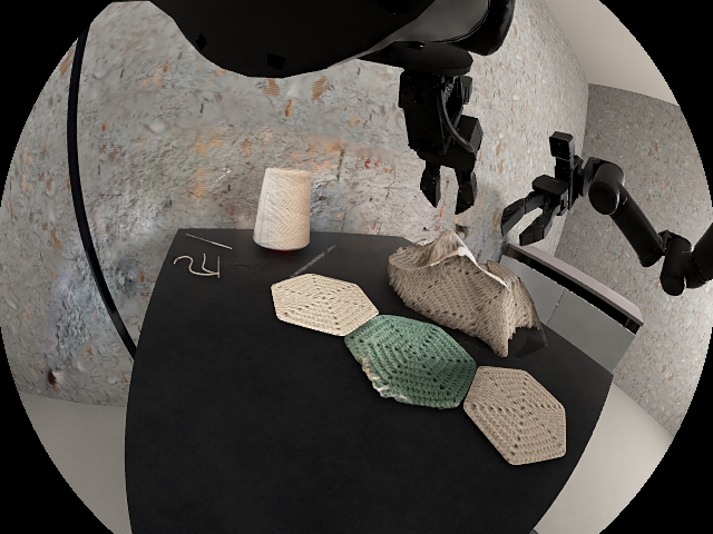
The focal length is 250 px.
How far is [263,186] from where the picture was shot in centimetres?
45.6

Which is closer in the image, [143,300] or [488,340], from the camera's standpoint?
[488,340]

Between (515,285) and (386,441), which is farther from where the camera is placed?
(515,285)

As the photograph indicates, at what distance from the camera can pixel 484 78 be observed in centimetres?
72.8

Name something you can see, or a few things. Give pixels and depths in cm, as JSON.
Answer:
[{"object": "black pipe", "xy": [109, 307], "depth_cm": 34.2}, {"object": "cream cord spool", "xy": [279, 213], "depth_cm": 45.6}, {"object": "cream crocheted motif", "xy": [335, 309], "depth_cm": 35.1}, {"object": "green crocheted hexagon", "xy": [403, 363], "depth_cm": 27.4}, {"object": "beige crocheted hexagon", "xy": [533, 419], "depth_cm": 20.0}]

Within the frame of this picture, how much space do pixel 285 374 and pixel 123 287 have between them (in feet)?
2.12

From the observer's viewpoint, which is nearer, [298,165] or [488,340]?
[488,340]

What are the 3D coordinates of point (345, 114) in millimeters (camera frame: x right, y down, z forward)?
(-29, -426, 602)

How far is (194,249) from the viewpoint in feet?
1.42

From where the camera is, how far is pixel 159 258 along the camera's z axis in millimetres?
522

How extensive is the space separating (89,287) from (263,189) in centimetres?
62.8

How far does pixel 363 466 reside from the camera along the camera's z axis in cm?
15.4

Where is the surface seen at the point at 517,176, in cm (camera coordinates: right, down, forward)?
(87.0, -49.1, 108.9)

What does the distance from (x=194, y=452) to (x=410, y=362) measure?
0.24 meters

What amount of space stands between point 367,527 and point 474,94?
1.18m

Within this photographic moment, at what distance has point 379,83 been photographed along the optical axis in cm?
59.6

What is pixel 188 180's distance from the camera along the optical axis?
49.4 cm

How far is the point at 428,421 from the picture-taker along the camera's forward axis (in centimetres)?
20.5
